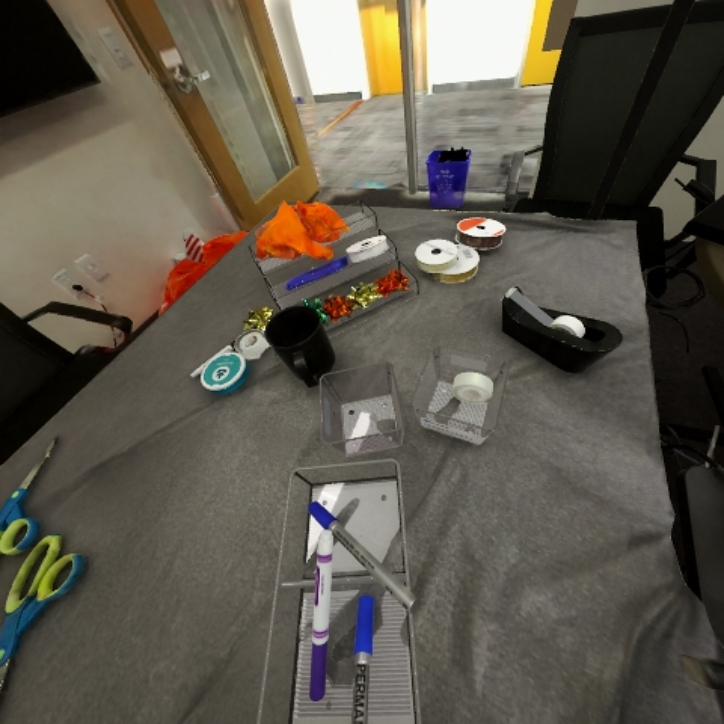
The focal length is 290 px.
Does a 20 centimeters opening suffice to grasp the clear tray @ x=438, y=361 across its width?
A) No
B) Yes
Answer:
B
To grasp the small clear tray @ x=370, y=417, what opening width is needed?
A) 10 centimeters
B) 19 centimeters
Answer:
A
quick check: the small clear tray @ x=370, y=417 or the white ribbon spool @ x=433, y=263 closer to cam?
A) the small clear tray
B) the white ribbon spool
Answer:
A
Depth estimate for the clear tray @ x=438, y=361, please.
A) 125 centimeters
B) 41 centimeters
C) 23 centimeters
D) 71 centimeters
Answer:
B
